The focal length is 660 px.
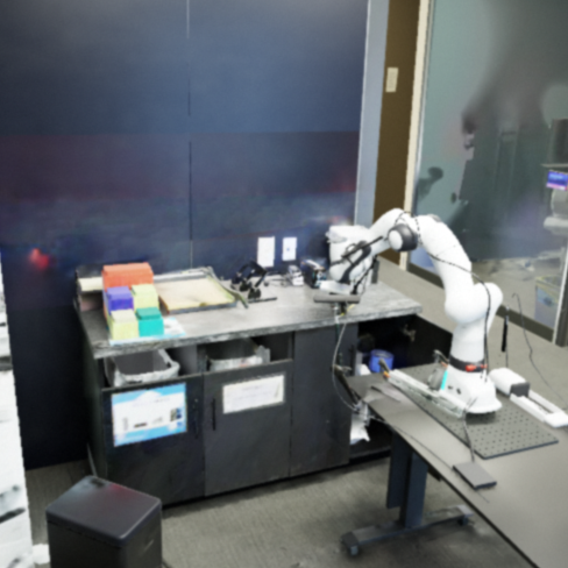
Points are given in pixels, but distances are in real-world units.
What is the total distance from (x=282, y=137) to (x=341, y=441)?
4.830 ft

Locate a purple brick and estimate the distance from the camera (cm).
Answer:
(116, 295), 261.6 cm

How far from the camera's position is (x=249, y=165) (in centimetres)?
317.6

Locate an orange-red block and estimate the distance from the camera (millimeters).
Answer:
(136, 271), 2718 millimeters

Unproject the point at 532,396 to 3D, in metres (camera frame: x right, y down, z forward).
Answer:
(0.910, 0.411, 2.428)

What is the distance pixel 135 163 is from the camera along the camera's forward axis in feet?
9.71

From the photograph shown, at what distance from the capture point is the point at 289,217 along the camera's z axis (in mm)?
3343

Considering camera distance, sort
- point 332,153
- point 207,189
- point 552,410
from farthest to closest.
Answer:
point 332,153 → point 207,189 → point 552,410

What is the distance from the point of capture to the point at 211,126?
9.986 feet

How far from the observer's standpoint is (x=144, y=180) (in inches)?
118.03

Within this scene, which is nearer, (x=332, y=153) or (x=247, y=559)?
(x=247, y=559)

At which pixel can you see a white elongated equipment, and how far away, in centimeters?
(506, 381), 243.5 centimeters

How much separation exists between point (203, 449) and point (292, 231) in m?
1.18

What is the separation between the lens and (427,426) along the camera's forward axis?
2222 mm

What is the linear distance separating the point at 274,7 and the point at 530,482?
2241 mm

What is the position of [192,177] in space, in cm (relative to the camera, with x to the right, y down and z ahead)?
(-42.3, -49.3, 308.1)

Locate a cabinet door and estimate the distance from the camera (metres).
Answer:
(233, 424), 2.842 metres

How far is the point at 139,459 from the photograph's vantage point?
106.57 inches

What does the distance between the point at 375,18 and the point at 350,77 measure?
298 millimetres

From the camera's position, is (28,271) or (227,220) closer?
(28,271)

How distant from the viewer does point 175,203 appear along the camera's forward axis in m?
3.08
